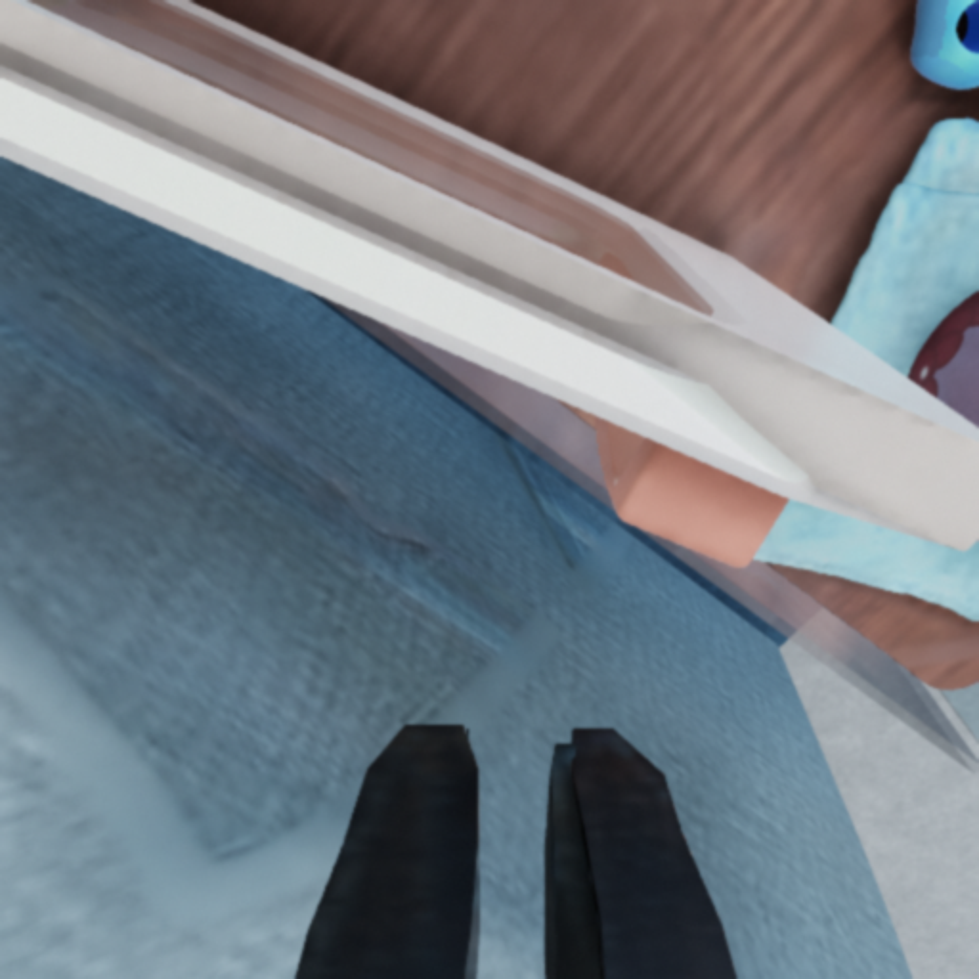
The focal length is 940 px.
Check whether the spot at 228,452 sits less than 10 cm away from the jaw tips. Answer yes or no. No.
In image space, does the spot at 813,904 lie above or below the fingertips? Below.
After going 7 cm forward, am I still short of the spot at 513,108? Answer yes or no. Yes.
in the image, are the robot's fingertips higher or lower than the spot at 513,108 Lower.
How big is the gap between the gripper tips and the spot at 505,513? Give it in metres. Approximately 0.292 m.
